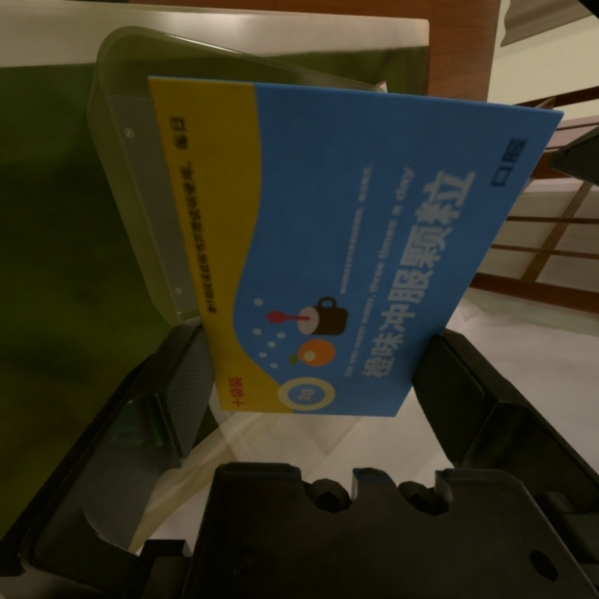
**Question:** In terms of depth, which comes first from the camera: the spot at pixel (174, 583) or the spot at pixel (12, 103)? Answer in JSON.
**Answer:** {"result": "spot at pixel (174, 583)"}

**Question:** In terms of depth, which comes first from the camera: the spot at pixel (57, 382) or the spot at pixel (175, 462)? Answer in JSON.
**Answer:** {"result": "spot at pixel (175, 462)"}

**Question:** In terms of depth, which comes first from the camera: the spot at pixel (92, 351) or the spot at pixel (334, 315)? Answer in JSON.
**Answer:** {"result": "spot at pixel (334, 315)"}

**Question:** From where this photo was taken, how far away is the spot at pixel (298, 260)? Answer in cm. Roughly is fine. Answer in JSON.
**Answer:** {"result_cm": 6}

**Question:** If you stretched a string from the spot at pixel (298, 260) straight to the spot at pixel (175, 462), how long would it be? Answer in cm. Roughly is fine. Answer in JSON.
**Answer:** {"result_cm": 6}

